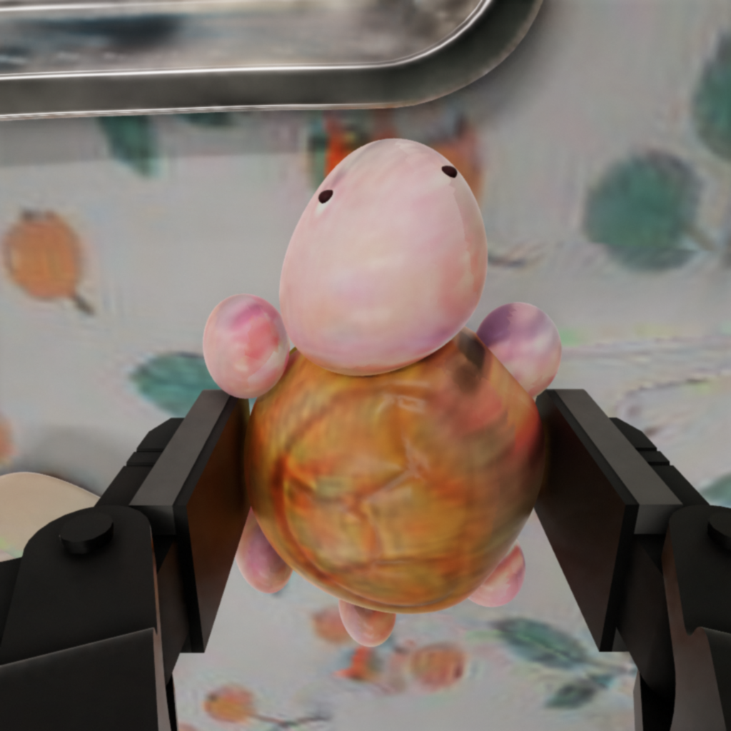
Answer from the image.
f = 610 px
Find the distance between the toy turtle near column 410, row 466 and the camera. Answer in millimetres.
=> It's about 83 mm away.
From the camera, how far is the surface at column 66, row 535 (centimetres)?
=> It's roughly 6.1 cm from the lens.
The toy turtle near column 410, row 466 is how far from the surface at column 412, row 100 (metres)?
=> Approximately 0.095 m.
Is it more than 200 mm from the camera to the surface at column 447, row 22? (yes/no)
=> No.
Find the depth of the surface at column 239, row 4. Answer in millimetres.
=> Its depth is about 148 mm.
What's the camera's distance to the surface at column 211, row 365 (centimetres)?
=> Roughly 9.2 cm from the viewpoint.
